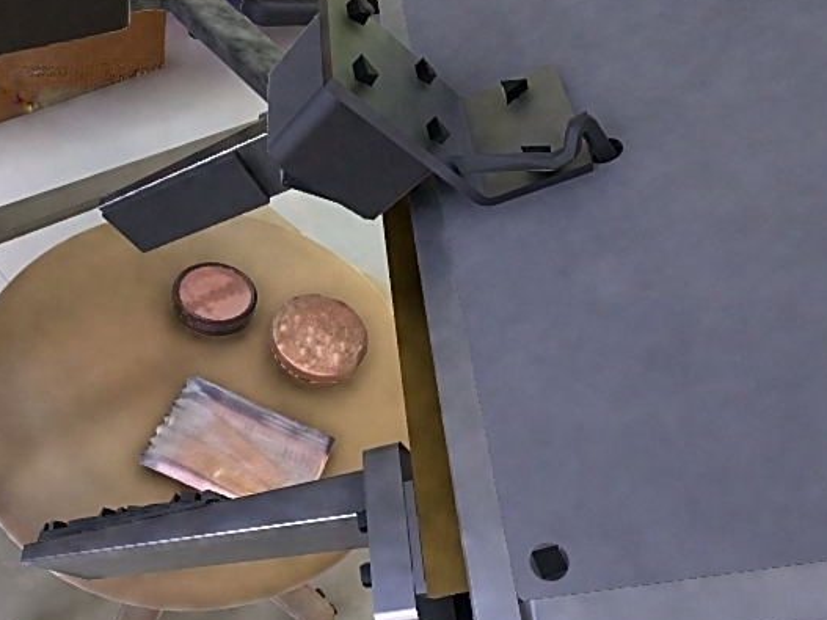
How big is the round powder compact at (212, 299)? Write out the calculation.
Real size ≈ 6.0 cm
Edge pixels: (171, 299), (256, 299)
Apparent size = 256 − 171 = 85 px
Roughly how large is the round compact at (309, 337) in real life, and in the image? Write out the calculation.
Real size ≈ 7.0 cm
Edge pixels: (273, 319), (360, 362)
Apparent size = √((360 − 273)² + (362 − 319)²) = 97 px
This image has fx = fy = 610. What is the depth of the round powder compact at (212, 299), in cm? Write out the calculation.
Depth = focal length × real size / apparent size = 610 × 6.0 / 85 = 43.1 cm
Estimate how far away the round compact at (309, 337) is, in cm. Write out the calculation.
Depth = focal length × real size / apparent size = 610 × 7.0 / 97 = 44.0 cm
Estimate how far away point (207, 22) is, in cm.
45.3
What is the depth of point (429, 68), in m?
0.104
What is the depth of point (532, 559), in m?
0.075
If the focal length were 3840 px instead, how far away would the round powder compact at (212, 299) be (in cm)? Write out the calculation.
Depth = focal length × real size / apparent size = 3840 × 6.0 / 85 = 271.1 cm
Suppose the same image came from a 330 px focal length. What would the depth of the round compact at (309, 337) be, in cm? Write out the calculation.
Depth = focal length × real size / apparent size = 330 × 7.0 / 97 = 23.8 cm
